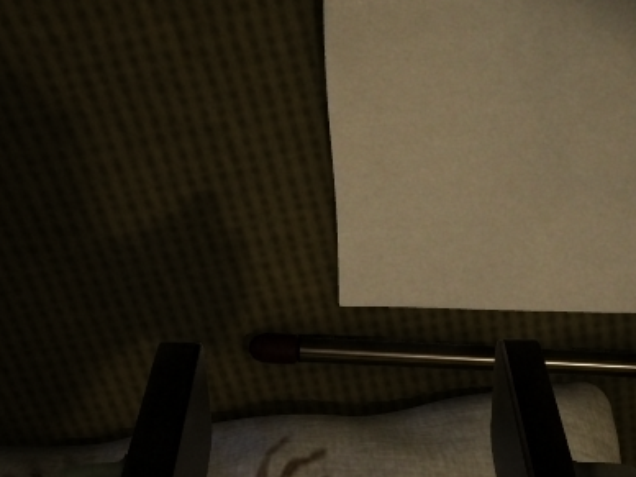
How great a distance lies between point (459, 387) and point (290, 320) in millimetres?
74

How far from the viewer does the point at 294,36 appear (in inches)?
12.82

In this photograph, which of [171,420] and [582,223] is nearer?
[171,420]

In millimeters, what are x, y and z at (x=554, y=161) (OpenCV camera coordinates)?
(82, -27, 342)

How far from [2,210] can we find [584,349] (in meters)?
0.22

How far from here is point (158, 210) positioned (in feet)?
1.17

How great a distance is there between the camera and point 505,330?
0.38 m

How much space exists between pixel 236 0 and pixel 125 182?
7.6cm

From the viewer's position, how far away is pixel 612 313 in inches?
14.85

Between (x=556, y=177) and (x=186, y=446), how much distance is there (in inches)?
9.01

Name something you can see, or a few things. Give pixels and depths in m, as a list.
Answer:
- pen (327, 351): 0.372 m

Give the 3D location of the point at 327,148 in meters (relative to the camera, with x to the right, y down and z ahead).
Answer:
(0.003, -0.031, 0.345)

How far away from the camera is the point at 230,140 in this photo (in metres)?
0.34

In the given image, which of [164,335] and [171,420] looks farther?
[164,335]

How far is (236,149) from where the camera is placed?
34.6 cm

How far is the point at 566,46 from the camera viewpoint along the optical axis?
0.32 meters

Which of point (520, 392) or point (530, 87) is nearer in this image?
point (520, 392)

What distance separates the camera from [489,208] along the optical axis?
352 mm
